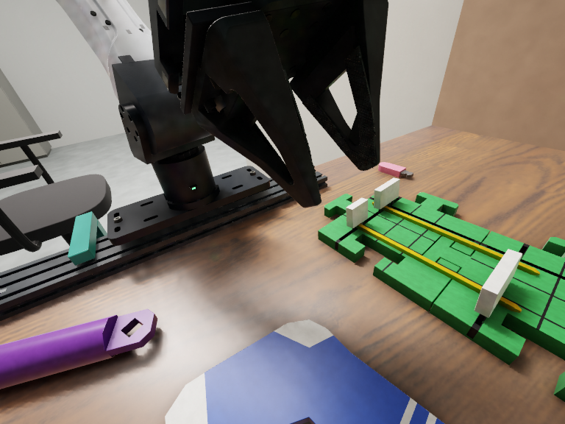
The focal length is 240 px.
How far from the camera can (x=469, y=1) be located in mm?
458

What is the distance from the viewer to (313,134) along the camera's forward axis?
41.70 inches

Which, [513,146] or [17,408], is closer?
[17,408]

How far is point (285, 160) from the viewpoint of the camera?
0.11m

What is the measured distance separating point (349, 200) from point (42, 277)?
0.37 m

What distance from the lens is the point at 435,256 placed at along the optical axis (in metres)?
0.23

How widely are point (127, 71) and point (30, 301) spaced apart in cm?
25.0

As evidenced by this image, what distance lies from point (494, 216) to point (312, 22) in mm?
327

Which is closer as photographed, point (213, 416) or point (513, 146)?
point (213, 416)

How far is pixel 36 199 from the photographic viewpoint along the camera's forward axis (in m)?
1.06

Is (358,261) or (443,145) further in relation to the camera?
(443,145)

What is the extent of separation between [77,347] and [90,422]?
2.00 inches

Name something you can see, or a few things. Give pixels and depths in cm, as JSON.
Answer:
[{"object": "white block", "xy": [507, 261], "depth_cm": 18.3}, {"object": "rod", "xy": [470, 285], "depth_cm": 20.1}, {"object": "puzzle mat", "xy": [411, 272], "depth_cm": 22.1}, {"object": "purple cylinder", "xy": [51, 353], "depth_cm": 17.6}]

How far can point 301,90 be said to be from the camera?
0.15 metres

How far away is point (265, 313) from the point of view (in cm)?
21.6

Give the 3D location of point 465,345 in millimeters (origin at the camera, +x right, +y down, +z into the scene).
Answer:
(138, 101, 180)

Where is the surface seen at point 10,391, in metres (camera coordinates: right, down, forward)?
(-0.208, 0.137, 0.182)

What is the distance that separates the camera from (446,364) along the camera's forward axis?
0.560 ft
